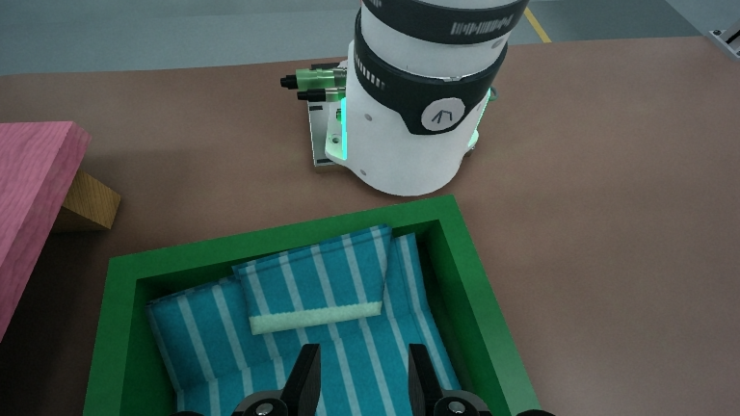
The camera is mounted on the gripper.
point-to-point distance the spot at (427,121)–the spot at (84,184) (cm)	32.4
nearer item, the spot at (644,373) vs the spot at (427,121)	spot at (427,121)
camera depth of the spot at (635,238) (cm)	32.4
the spot at (644,373)–the spot at (378,222) distance (cm)	28.3
